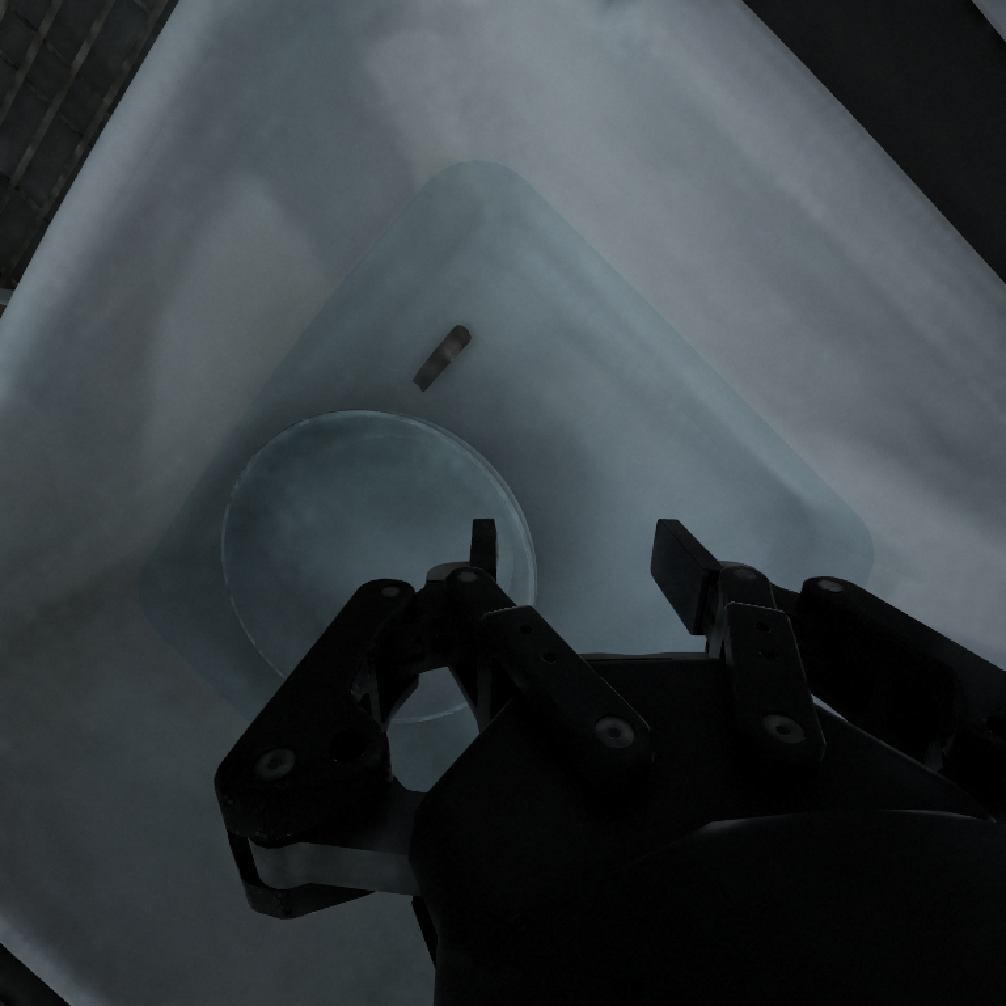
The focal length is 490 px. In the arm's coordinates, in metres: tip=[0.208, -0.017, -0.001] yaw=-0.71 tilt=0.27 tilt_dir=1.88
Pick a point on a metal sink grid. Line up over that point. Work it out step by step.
Metal sink grid: pixel (130, 58)
Spot straight below the gripper: (577, 502)
Offset right in the picture ≈ -0.283 m
Offset up in the picture ≈ 0.245 m
Picture right, in the arm's axes = (cos(yaw), sin(yaw)) = (cos(-0.71), sin(-0.71)) = (0.758, -0.652)
Picture up, in the arm's axes = (-sin(yaw), cos(yaw)) = (0.652, 0.758)
Move = offset right × picture right + offset up × picture up = -0.283 × (0.758, -0.652) + 0.245 × (0.652, 0.758) = (-0.055, 0.370) m
New position = tip + move = (0.208, -0.017) + (-0.055, 0.370) = (0.153, 0.353) m
Length of the move = √((-0.055)² + 0.370²) = 0.374 m
Lined up before the move (within 0.02 m)? 0.374 ≥ 0.02, so no
